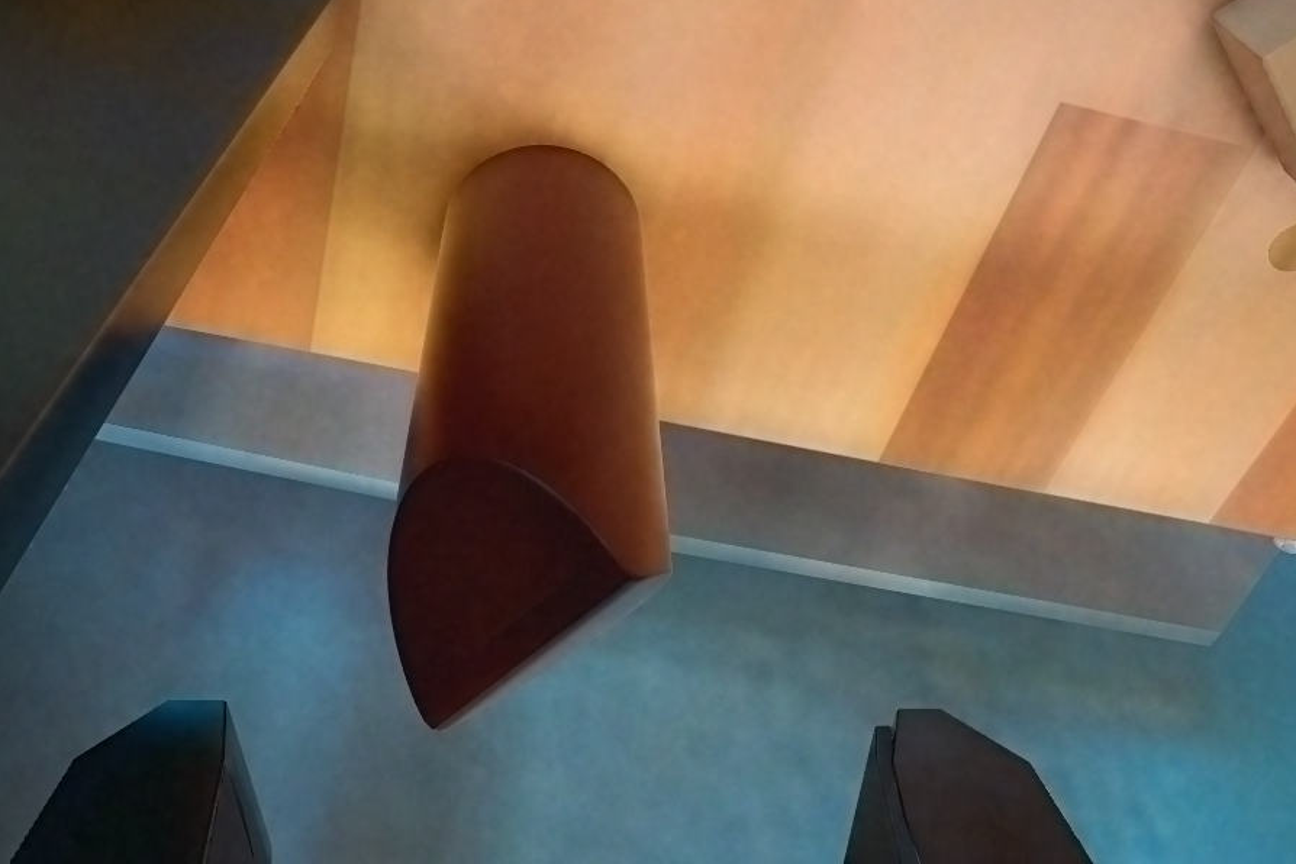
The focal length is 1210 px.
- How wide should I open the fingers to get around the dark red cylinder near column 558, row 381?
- About 25 millimetres.
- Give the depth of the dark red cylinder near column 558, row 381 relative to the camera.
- About 118 millimetres.
